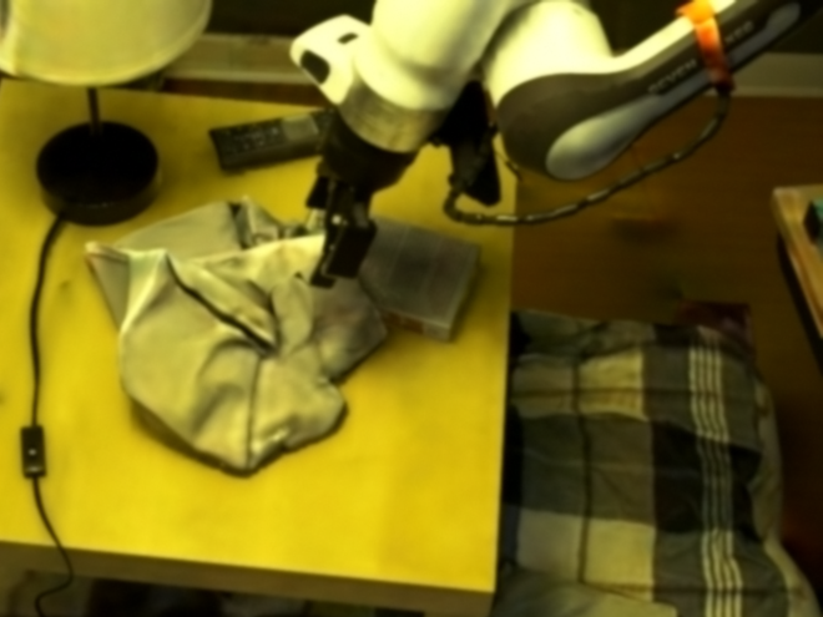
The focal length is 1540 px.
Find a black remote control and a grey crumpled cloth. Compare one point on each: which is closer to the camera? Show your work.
Black remote control: pixel (268, 143), depth ≈ 154.7 cm
Grey crumpled cloth: pixel (221, 400), depth ≈ 134.1 cm
Comparison: 134.1 < 154.7
Answer: grey crumpled cloth
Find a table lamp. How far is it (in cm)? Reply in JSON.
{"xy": [112, 181], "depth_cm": 150.7}
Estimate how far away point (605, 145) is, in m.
1.12
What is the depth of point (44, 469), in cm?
133.2
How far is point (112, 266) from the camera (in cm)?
140.7
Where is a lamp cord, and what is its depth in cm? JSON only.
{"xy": [36, 454], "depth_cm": 134.0}
